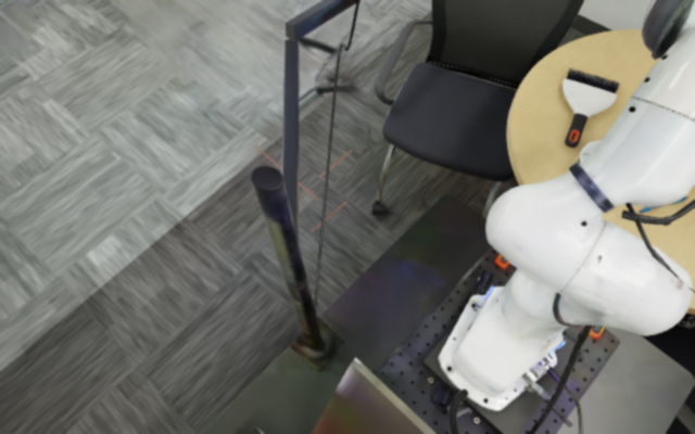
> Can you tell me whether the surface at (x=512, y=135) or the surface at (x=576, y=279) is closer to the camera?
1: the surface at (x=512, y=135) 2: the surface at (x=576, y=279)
2
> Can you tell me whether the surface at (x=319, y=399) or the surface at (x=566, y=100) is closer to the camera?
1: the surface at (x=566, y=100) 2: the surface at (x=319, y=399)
2
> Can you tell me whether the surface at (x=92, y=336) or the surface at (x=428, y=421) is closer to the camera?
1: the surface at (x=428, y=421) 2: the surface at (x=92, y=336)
1
